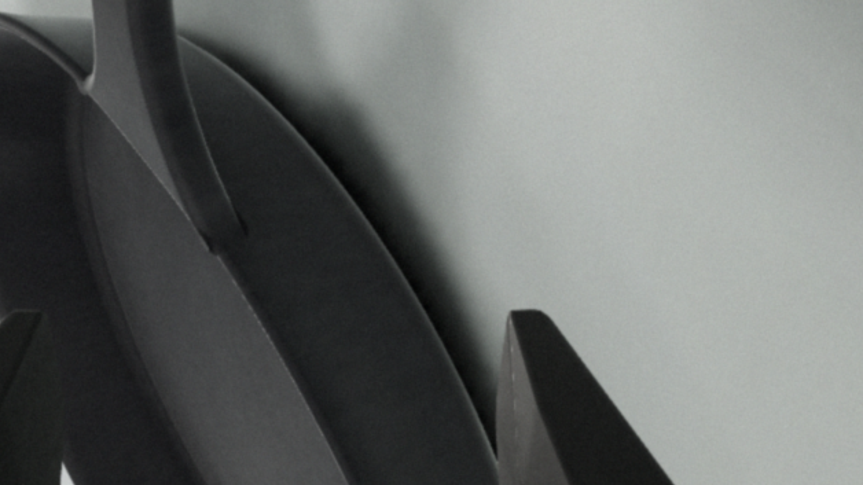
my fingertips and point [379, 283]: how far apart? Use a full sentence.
The distance separating point [379, 283] from the fingertips is 116 millimetres.
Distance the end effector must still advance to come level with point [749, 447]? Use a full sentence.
Moving straight along its axis, the tool tip reaches the level of point [749, 447] after 34 millimetres.
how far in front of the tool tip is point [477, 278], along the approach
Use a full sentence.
The axial distance from the jaws to point [477, 278] is 80 millimetres.
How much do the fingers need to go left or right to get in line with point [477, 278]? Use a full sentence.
The arm's lateral step to align the jaws with point [477, 278] is 29 millimetres right.
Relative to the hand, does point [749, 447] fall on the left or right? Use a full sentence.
Compared with the jaws, point [749, 447] is off to the right.
